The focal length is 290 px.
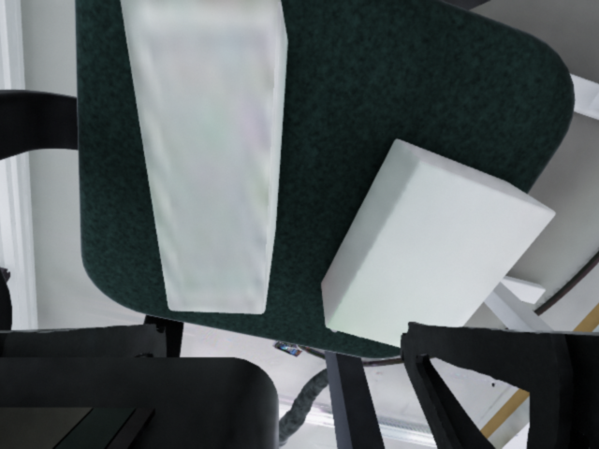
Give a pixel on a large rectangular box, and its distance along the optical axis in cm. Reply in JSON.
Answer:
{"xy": [185, 69], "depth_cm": 14.9}

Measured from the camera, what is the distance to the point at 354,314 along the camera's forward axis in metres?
0.317

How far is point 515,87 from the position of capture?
0.295 meters

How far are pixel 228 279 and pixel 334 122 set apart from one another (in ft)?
0.640

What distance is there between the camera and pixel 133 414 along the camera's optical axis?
0.024 m

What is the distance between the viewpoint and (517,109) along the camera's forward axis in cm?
30.4

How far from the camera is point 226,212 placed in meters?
0.183

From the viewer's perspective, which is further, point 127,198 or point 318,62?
point 127,198

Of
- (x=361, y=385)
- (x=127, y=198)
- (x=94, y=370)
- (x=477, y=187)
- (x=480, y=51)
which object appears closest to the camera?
(x=94, y=370)

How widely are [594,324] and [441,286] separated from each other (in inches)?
6.64

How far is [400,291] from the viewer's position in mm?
306

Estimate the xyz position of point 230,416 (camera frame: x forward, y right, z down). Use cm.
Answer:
(2.6, -0.6, 1.7)

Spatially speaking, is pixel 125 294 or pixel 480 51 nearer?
pixel 480 51

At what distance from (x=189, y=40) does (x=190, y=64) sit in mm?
10

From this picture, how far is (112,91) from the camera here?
0.921 feet

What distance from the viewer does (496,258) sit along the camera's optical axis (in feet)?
0.959

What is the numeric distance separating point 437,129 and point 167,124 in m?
0.269

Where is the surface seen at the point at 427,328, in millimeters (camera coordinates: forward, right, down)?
(92, 40, 33)
